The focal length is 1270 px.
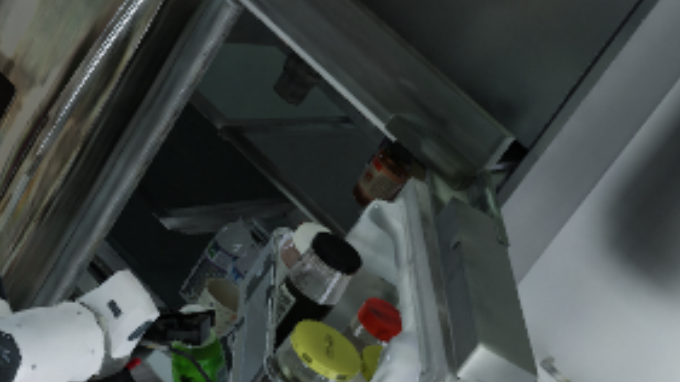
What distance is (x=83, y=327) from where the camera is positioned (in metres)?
1.33

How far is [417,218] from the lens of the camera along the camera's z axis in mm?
1499

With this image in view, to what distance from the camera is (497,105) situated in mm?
1658

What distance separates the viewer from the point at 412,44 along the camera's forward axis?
1.71m

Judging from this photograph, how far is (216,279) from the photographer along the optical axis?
7.169ft

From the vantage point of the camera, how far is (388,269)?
1.61 meters

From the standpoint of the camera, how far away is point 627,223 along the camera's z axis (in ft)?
6.52

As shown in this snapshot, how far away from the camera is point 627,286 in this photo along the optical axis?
200.1 centimetres

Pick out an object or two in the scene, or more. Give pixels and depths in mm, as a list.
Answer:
- yellow lidded jar [281,366]: 1309 mm
- open fridge door [453,342]: 1256 mm
